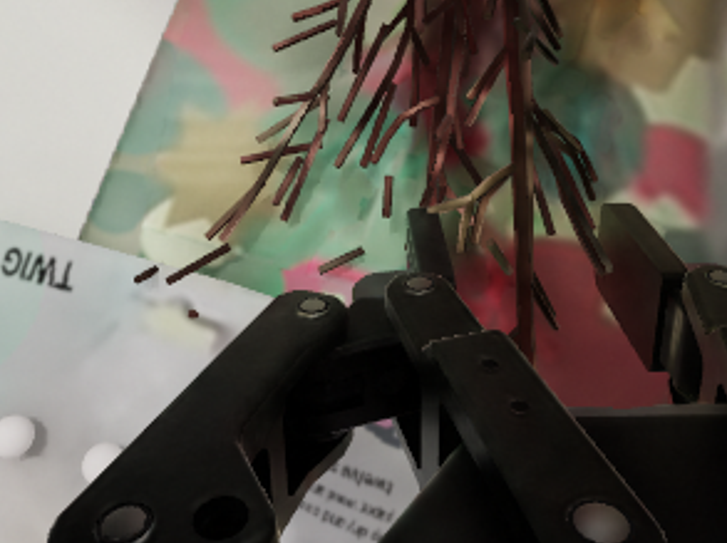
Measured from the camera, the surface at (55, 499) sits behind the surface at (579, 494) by 113 mm.
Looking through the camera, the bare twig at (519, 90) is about 164 mm away.
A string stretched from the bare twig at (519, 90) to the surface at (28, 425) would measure 144 mm.
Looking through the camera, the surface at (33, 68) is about 186 mm away.
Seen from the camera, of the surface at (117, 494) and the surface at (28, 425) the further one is the surface at (28, 425).
